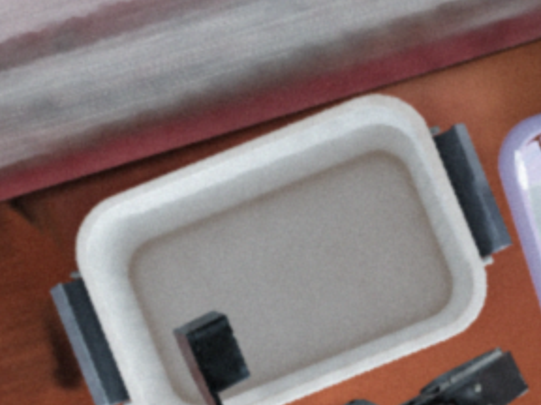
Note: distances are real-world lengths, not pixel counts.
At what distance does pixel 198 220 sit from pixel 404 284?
144 millimetres

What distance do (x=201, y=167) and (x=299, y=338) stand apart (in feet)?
0.57

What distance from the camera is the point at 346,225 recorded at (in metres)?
3.11

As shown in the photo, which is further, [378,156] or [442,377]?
[378,156]

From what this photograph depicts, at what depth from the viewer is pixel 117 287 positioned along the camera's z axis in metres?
3.05

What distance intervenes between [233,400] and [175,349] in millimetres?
65

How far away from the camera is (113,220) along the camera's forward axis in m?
3.02

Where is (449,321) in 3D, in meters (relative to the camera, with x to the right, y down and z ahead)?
(0.114, 0.076, 2.983)

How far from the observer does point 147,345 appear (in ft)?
10.09

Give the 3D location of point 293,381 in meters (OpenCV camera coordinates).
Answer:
(0.015, 0.115, 3.016)

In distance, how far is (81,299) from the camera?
299.9 centimetres

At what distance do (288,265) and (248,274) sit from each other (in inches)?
1.06

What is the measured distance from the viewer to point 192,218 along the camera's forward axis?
3100 mm

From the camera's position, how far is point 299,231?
3108mm

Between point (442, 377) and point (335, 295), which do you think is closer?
point (442, 377)

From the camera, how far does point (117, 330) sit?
2985 millimetres
